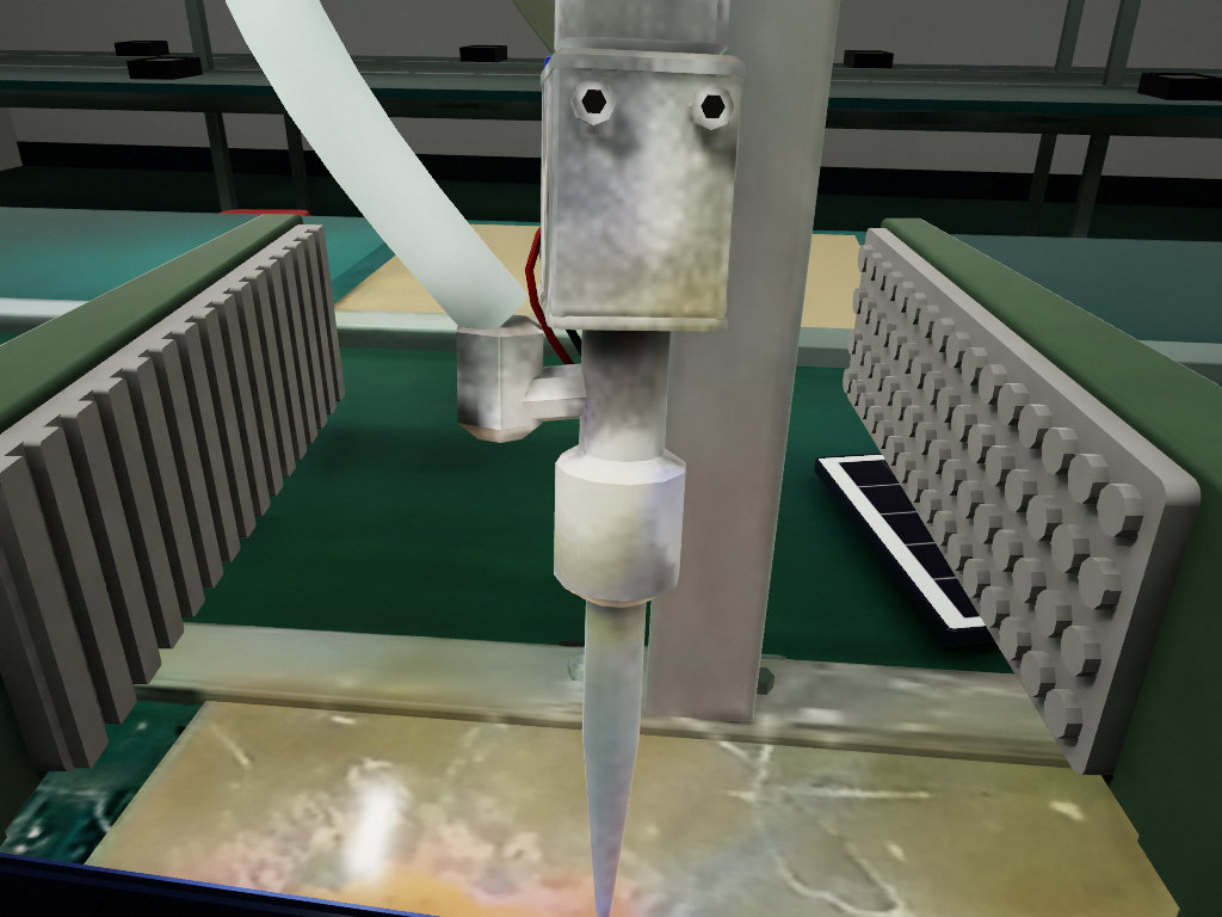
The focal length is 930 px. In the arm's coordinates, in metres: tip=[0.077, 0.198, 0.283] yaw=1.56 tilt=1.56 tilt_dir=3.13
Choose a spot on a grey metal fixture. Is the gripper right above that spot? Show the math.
Grey metal fixture: at (618, 164)
Spot straight below the gripper: below the image
Gap right in the image ~ 0.004 m
Gap up in the image ~ 0.041 m
Image right, in the arm's axes = (cos(yaw), sin(yaw)) = (cos(1.56), sin(1.56)) = (0.011, 1.000)
Image up, in the arm's axes = (-sin(yaw), cos(yaw)) = (-1.000, 0.011)
Move = gap right * image right + gap up * image up = 0.004 * (0.011, 1.000) + 0.041 * (-1.000, 0.011) = (-0.041, 0.004) m
Target = tip + move = (0.077, 0.198) + (-0.041, 0.004) = (0.036, 0.202) m
Length of the move = sqrt((-0.041)**2 + 0.004**2) = 0.041 m
Lined up (within 0.02 m)? 0.041 >= 0.02, so no
